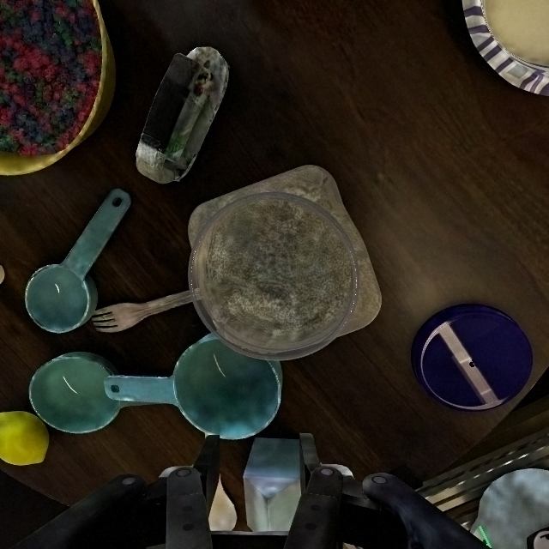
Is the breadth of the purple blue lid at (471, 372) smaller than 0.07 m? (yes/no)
No
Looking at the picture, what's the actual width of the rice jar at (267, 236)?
About 0.096 m
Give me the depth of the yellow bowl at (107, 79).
About 0.287 m
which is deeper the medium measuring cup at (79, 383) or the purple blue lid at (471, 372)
The medium measuring cup
